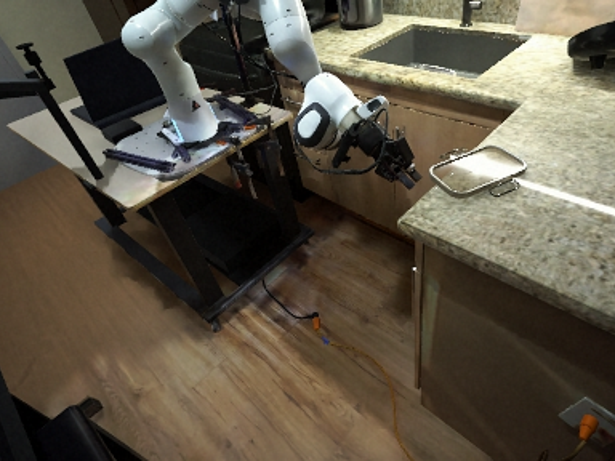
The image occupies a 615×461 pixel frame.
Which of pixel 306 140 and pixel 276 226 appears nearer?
pixel 306 140

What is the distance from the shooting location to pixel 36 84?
1.05 metres

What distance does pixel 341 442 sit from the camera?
124.5 cm

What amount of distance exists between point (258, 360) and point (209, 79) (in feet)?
4.93

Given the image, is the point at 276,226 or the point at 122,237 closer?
the point at 276,226

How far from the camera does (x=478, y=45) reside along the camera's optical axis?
147.3 centimetres

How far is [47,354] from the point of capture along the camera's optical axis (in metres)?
1.77

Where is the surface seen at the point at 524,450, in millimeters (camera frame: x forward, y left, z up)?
(950, -570, -579)

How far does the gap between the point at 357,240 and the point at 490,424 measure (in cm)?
106.6

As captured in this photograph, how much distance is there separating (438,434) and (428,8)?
1.71 m

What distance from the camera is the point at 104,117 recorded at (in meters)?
1.66

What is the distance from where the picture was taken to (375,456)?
3.914ft

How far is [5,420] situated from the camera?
0.78m

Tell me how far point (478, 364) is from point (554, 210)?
16.45 inches

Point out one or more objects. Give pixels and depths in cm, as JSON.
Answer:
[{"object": "cabinet door", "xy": [418, 306], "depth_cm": 91.2}, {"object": "clear lid", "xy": [466, 184], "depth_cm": 75.1}]

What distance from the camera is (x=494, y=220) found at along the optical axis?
0.68 metres

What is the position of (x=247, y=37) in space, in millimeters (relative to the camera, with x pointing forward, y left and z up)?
(1838, 281, 921)

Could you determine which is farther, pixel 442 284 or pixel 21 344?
pixel 21 344
